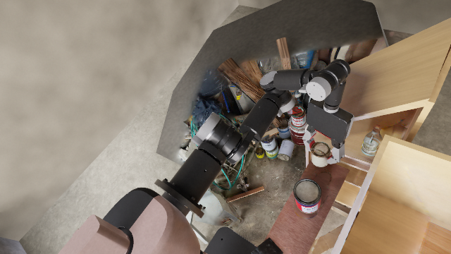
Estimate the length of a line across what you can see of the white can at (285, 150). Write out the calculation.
Actual size ~ 17.1 cm
Edges: (283, 160), (289, 140)
Size in pixels = sqrt((289 - 283)**2 + (160 - 140)**2) = 21 px
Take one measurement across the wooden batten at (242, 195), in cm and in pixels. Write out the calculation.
Actual size ~ 31.1 cm
Edges: (226, 201), (264, 188)
Size in pixels = sqrt((264 - 226)**2 + (201 - 188)**2) = 40 px
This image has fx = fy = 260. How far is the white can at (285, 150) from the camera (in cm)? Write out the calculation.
Distance = focal length * actual size / size in pixels = 260 * 17.1 / 21 = 211.7 cm
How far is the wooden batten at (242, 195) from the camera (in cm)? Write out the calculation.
Distance = focal length * actual size / size in pixels = 260 * 31.1 / 40 = 202.2 cm
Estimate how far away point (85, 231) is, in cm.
46.2
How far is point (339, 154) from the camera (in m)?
0.925
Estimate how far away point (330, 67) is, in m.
0.694
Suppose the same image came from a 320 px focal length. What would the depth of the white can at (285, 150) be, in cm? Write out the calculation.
Distance = focal length * actual size / size in pixels = 320 * 17.1 / 21 = 260.6 cm
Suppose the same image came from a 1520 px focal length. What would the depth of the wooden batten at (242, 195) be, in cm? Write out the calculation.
Distance = focal length * actual size / size in pixels = 1520 * 31.1 / 40 = 1181.8 cm
